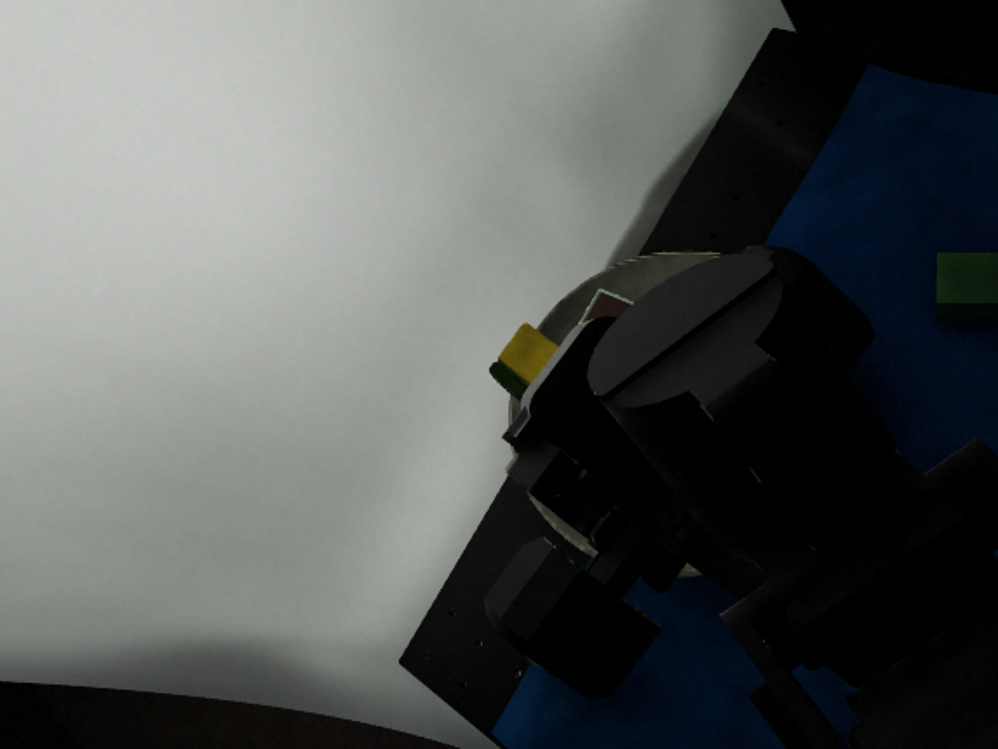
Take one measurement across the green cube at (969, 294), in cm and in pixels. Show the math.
Actual span ≈ 4.0 cm
Endpoints: (969, 252), (969, 323)
Apparent span = 323 − 252 = 71 px
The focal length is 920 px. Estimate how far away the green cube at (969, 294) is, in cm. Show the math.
Depth = focal length × actual span / apparent span = 920 × 4.0 / 71 = 51.8 cm
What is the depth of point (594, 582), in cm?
34.5
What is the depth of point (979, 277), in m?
0.49
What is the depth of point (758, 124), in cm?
62.1
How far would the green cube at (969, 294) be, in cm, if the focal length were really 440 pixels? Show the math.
Depth = focal length × actual span / apparent span = 440 × 4.0 / 71 = 24.8 cm
